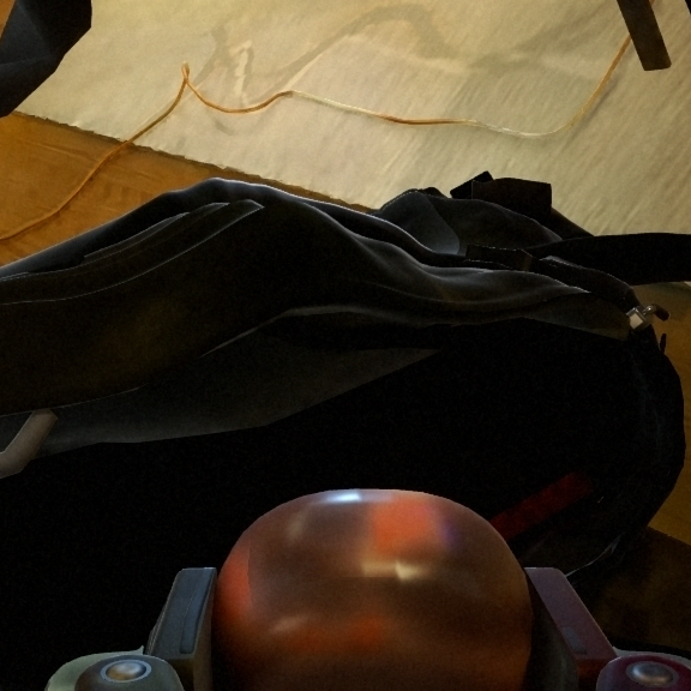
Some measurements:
The red marker sits 30.9 cm from the gripper's fingertips.
The black backpack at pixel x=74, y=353 sits 7.5 cm from the gripper's fingertips.
